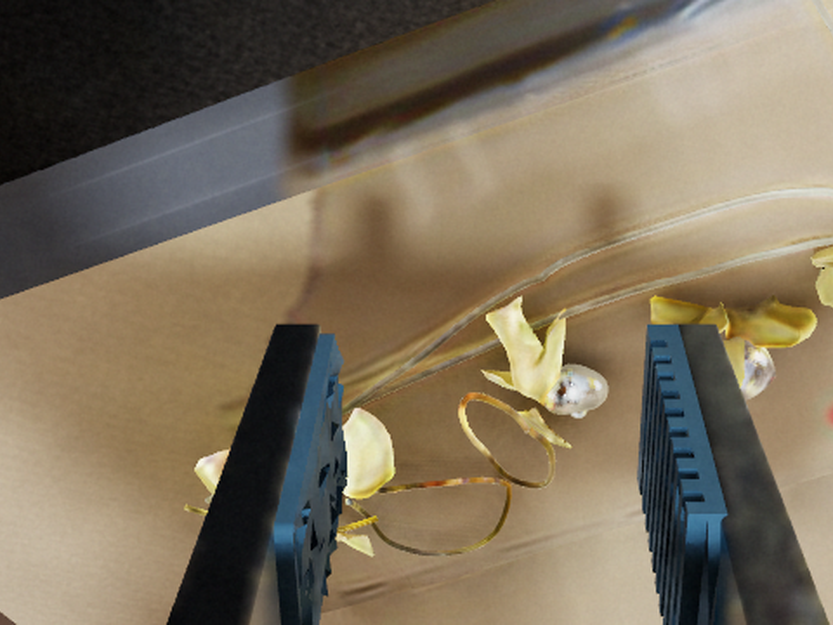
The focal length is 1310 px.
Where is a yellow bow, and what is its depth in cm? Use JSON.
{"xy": [535, 375], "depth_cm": 34.0}
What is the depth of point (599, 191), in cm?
30.6
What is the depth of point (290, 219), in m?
0.308
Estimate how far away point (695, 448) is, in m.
0.143
